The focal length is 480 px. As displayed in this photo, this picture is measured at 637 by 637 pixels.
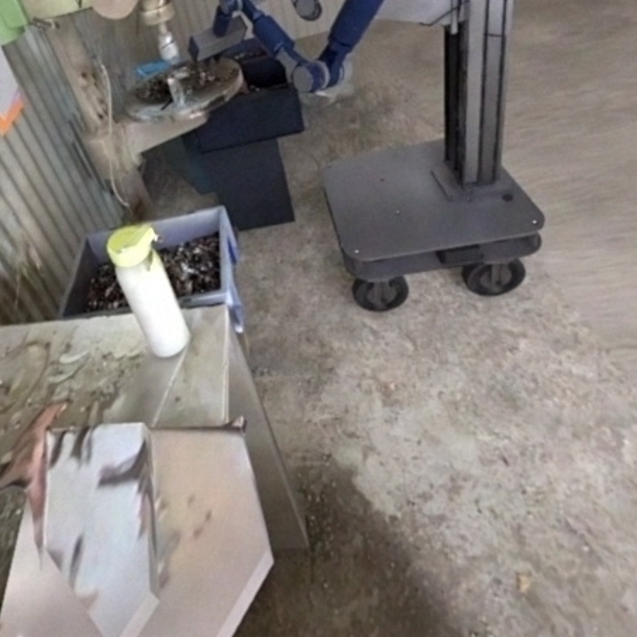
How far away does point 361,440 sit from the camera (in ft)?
5.18

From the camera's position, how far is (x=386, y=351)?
5.690ft

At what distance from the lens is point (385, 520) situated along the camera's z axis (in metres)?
1.47

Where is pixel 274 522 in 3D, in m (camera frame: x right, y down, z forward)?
(-0.140, 0.426, 1.328)

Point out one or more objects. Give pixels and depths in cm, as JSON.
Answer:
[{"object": "white bottle", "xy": [150, 281], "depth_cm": 68.3}]

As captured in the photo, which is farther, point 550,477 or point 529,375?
point 529,375

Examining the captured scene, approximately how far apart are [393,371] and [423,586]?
20.32 inches

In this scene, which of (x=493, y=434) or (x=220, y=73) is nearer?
(x=220, y=73)

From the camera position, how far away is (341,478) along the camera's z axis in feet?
5.00

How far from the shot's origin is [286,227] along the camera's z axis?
212.1 centimetres

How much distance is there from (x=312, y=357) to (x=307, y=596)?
610 mm

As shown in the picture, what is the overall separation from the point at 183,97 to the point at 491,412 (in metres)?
1.20

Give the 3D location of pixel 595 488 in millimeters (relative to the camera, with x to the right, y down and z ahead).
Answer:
(581, 321, 1491)

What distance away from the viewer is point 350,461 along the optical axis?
1.55m

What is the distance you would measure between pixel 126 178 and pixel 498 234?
1082mm

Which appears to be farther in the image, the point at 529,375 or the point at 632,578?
the point at 529,375

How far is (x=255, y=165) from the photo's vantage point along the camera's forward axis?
73.54 inches

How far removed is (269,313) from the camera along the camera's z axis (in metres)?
1.86
